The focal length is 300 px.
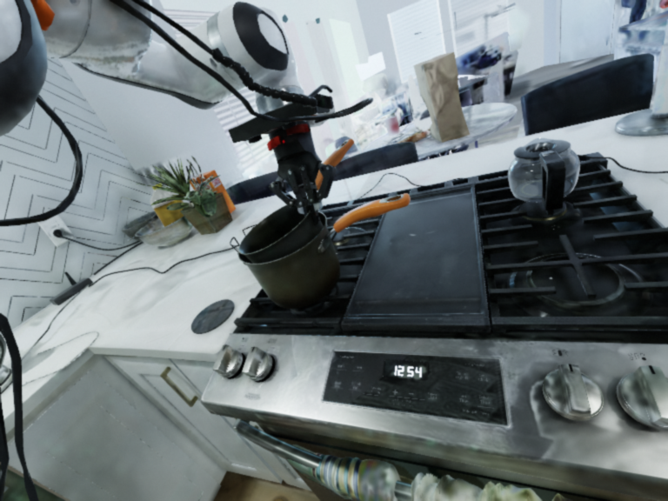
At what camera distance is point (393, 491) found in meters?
0.430

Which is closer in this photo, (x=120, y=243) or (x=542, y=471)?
(x=542, y=471)

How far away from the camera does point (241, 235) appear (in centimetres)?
116.2

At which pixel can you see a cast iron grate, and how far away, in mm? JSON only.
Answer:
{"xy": [654, 323], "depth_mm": 342}

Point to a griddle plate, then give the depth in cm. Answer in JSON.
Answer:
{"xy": [421, 244], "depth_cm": 63.8}

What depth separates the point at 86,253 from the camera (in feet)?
4.543

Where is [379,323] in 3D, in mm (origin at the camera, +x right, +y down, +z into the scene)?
(75, 120, 487)

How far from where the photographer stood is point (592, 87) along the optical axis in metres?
1.147

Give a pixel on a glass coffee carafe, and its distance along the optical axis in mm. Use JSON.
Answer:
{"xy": [550, 169], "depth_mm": 521}

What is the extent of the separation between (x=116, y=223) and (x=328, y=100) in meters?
1.547

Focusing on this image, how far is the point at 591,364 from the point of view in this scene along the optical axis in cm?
35.1

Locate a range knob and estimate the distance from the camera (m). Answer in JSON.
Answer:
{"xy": [257, 361], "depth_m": 0.520}

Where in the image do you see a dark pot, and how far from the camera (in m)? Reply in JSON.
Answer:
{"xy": [313, 264], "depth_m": 0.548}

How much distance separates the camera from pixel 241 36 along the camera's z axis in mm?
394

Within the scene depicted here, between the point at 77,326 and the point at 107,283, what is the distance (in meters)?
0.312

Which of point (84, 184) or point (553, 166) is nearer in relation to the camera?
point (553, 166)

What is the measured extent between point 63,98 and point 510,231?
74.44 inches

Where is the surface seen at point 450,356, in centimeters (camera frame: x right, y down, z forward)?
(16.5, 15.0, 42.2)

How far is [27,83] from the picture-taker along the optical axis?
0.420ft

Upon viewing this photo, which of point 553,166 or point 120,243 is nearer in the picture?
point 553,166

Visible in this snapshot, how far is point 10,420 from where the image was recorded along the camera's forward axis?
685 mm

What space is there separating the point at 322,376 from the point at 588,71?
1473 millimetres
